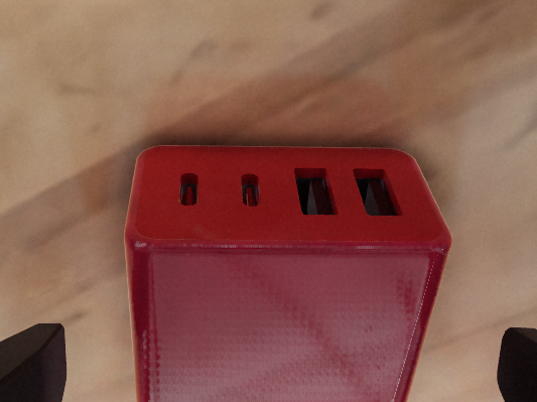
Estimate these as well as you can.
(1) Where does the point at [376, 104] lie vertically with respect to the gripper's line of approach, according to the wrist camera in m? Positive means up.
Solution: +0.041
(2) is the point at [153, 59] more right than the gripper fingers
Solution: No.
(3) Looking through the wrist camera, do I go up or down to face the point at [153, 59] head-on?
Solution: up
(4) do i go right to grab the point at [376, 104]?
Solution: Yes.
